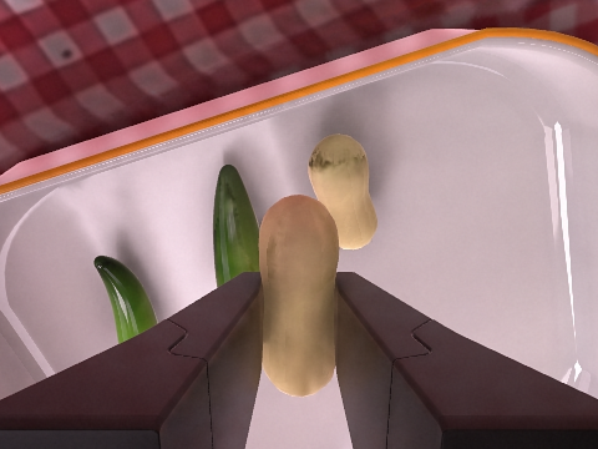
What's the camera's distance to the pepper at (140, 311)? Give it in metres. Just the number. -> 0.223
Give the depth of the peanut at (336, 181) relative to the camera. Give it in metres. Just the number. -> 0.201
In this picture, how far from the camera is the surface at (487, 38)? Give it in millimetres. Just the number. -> 168
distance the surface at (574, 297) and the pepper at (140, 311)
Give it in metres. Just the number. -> 0.140
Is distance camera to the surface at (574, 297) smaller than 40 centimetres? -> yes
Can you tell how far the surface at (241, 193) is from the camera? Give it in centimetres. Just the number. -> 20.9
